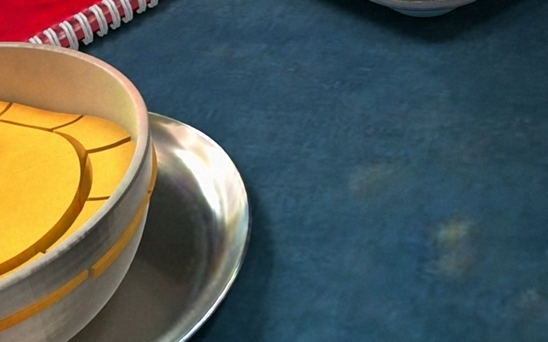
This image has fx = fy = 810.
Along the viewing direction, how far away is the spot at <188, 169>? (in cm) Return JSON.
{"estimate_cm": 28.7}
Give me the range from the camera to the spot at <105, 326>. (in cm) Return JSON.
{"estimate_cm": 23.6}
Depth of the spot at <187, 266> from the viewer? (in cm) Return JSON.
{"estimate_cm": 25.2}
Find the distance between the spot at <16, 43> and the camera. (in cm) Return JSON.
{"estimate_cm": 25.4}
Depth check: is the spot at <25, 249> in front of the spot at <49, 74> from the camera's point of view? Return JSON.
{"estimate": true}
